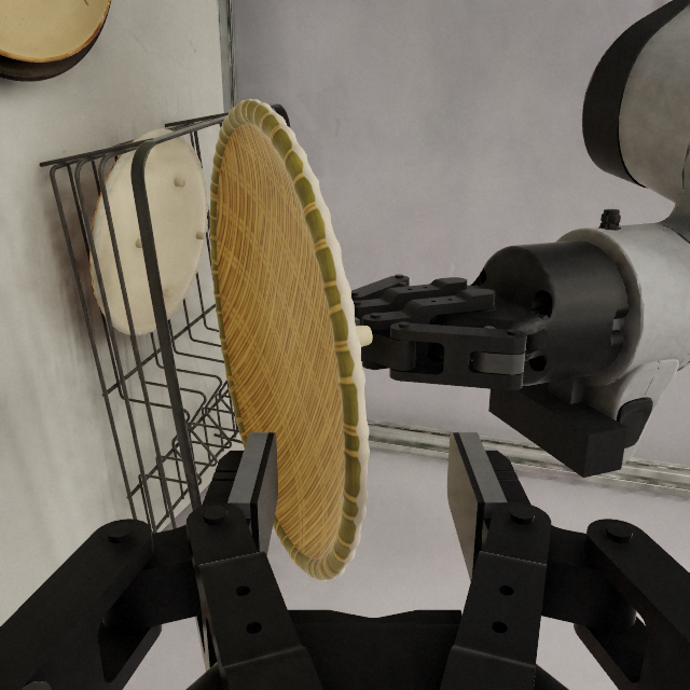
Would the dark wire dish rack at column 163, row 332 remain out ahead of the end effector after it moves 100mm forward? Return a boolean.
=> true
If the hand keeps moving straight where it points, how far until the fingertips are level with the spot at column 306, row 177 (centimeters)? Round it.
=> ~3cm
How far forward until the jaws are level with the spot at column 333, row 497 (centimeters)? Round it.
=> ~5cm
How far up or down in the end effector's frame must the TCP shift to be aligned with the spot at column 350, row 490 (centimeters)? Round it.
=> down 1cm
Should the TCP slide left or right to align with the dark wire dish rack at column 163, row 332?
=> left
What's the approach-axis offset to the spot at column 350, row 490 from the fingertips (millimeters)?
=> ~6mm
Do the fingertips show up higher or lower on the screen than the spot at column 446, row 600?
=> higher
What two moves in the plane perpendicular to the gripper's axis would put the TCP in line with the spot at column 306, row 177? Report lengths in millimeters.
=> left 16mm / up 74mm
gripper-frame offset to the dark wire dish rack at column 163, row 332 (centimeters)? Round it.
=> left 14cm / down 7cm / forward 31cm
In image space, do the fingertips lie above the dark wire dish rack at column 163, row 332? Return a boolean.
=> false
